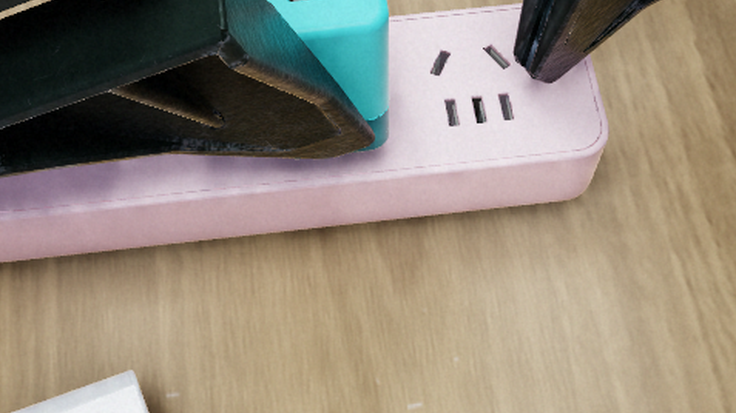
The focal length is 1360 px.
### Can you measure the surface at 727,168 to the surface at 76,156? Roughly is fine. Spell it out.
Sixteen centimetres

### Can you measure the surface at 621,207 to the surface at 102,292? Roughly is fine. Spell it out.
Thirteen centimetres

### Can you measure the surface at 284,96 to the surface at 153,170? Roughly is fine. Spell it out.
Five centimetres

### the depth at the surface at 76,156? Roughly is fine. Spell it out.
Twenty-six centimetres

